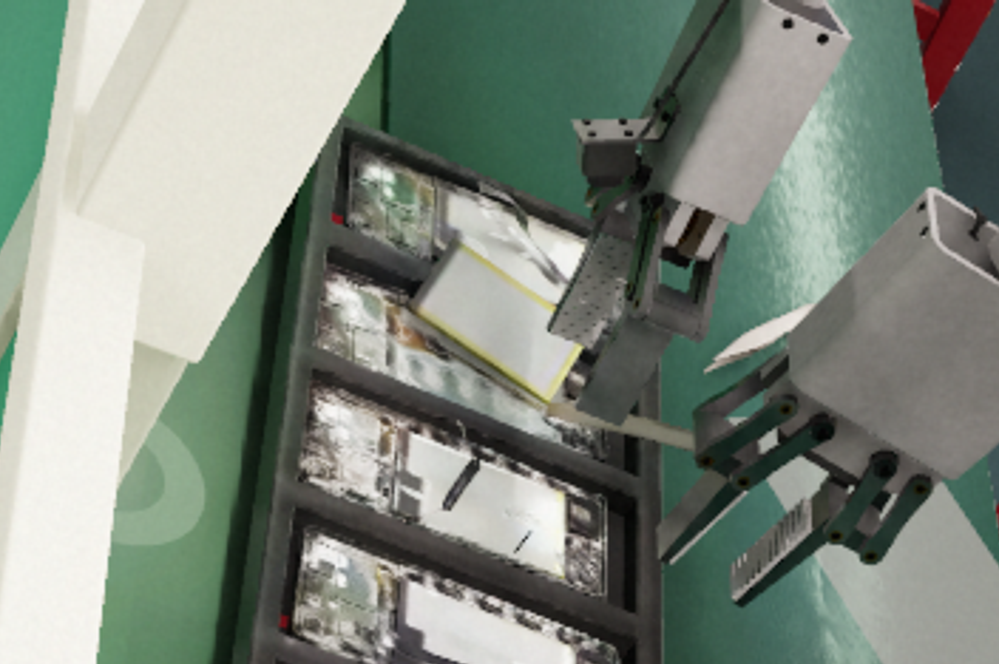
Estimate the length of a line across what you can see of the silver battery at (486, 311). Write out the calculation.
Real size ≈ 8.4 cm
Edges: (429, 272), (570, 369)
Apparent size = √((570 - 429)² + (369 - 272)²) = 171 px
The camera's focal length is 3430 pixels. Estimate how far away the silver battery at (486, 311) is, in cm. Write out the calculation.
Depth = focal length · real size / apparent size = 3430 · 8.4 / 171 = 168.5 cm
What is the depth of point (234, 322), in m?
1.658
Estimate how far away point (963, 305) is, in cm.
142.5
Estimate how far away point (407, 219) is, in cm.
172.9
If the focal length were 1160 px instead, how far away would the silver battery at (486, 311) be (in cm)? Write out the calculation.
Depth = focal length · real size / apparent size = 1160 · 8.4 / 171 = 57.0 cm
